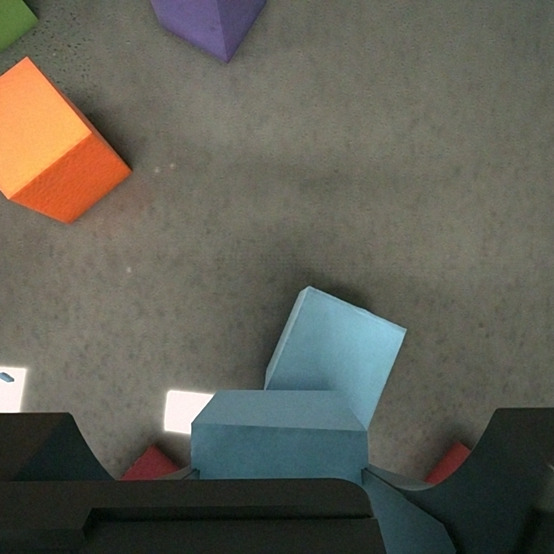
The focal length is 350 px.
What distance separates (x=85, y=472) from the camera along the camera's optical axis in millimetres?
53

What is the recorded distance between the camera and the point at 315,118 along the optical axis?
26.5cm

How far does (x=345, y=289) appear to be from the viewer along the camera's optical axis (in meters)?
0.253

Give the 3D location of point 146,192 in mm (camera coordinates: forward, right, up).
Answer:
(258, -97, 62)

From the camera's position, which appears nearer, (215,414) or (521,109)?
(215,414)

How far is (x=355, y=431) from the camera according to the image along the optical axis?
0.116m

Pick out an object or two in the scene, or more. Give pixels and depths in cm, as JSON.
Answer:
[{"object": "orange block", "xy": [66, 173], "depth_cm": 21.2}]

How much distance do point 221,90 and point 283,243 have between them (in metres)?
0.128

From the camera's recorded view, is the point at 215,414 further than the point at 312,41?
No

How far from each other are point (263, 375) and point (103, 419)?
0.379 ft

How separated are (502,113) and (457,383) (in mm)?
206

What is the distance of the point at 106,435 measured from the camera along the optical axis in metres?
0.243

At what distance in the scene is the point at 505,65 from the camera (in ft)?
0.885

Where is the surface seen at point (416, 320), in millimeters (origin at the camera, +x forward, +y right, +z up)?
(252, 101, -31)

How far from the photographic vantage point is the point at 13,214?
25.6cm

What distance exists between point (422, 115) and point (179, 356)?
0.255 metres

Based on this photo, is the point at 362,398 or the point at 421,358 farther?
the point at 421,358

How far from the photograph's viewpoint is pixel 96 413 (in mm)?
244
